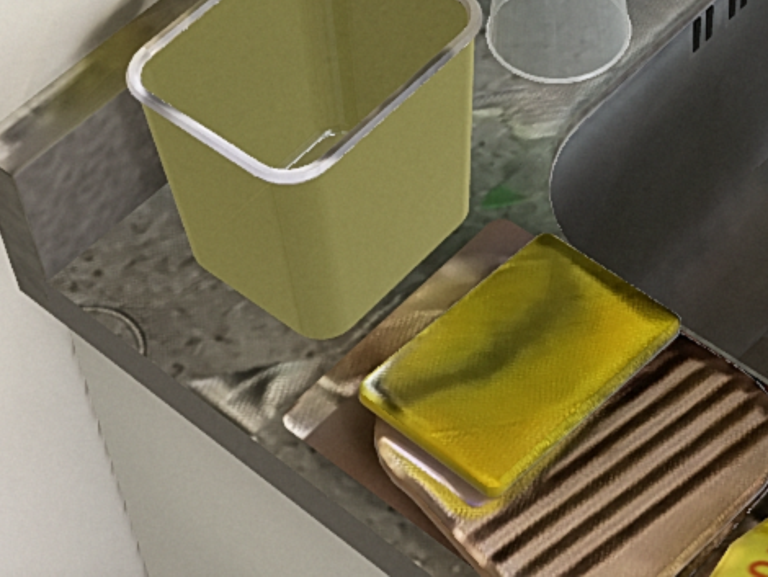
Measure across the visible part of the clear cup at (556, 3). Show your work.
Real span ≈ 6.3 cm
Endpoints: (492, 3), (625, 3)
Span in pixels = 625 - 492 = 133 px
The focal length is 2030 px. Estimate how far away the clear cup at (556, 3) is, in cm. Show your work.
Distance from the camera = focal length * real span / span in pixels = 2030 * 6.3 / 133 = 96.2 cm
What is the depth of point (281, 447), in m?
0.851
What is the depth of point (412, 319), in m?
0.861
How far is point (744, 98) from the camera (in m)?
1.119
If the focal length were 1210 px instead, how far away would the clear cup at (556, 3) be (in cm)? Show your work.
Distance from the camera = focal length * real span / span in pixels = 1210 * 6.3 / 133 = 57.3 cm
